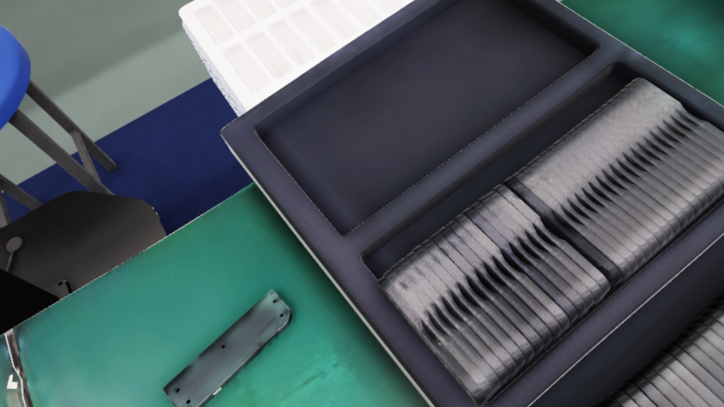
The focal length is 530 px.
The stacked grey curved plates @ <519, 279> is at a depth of 253 mm.
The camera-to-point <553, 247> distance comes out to 258 mm.
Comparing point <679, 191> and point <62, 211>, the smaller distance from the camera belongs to point <679, 191>.
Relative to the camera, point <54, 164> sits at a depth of 1342 mm.
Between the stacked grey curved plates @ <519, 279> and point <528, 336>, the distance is 27 mm.
